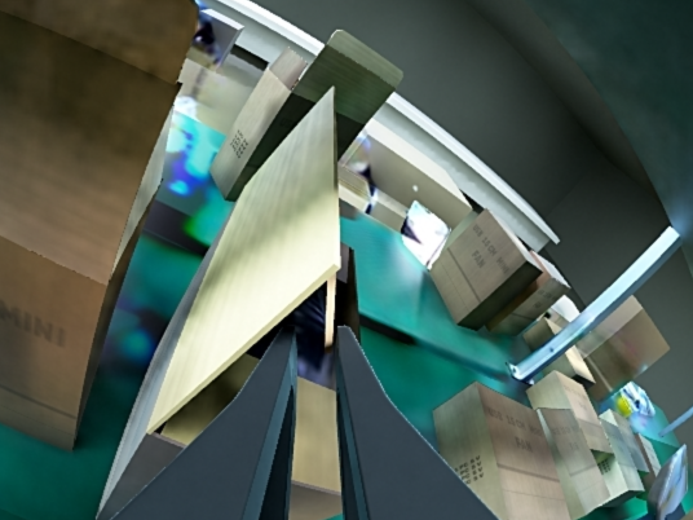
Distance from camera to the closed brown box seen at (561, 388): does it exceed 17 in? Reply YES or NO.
YES.

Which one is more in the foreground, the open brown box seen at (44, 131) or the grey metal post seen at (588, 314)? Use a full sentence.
Depth-wise, of the open brown box seen at (44, 131) and the grey metal post seen at (588, 314), the nearer is the open brown box.

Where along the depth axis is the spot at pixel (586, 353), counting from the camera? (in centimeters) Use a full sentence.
The spot at pixel (586, 353) appears at a camera distance of 120.9 cm.

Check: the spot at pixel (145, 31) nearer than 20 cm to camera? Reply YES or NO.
YES.

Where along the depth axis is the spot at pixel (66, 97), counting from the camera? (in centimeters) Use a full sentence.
The camera is separated from the spot at pixel (66, 97) by 8.4 cm.

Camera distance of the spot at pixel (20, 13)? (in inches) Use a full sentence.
The z-distance from the camera to the spot at pixel (20, 13) is 2.4 in.

